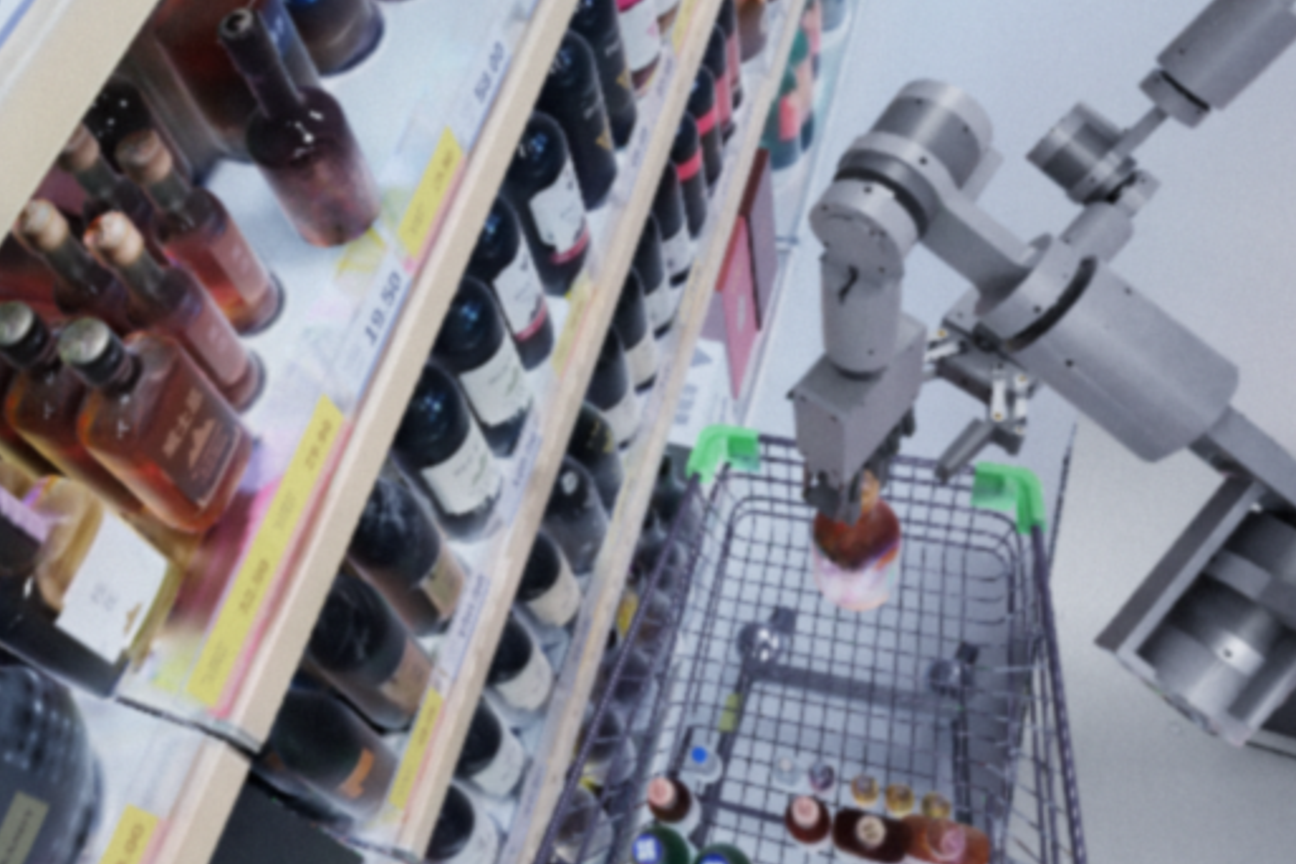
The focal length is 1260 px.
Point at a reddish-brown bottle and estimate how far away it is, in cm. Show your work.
Position in the image: (840, 569)
Endpoints: (811, 540), (901, 540)
Span in the image = 901 - 811 = 90 px
Real span: about 7.1 cm
Distance from the camera = focal length * real span / span in the image = 1260 * 7.1 / 90 = 99.4 cm
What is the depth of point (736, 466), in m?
1.437
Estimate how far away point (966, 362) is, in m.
1.048
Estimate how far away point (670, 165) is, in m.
1.562
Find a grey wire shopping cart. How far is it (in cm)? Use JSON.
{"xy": [736, 445], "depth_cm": 139.1}
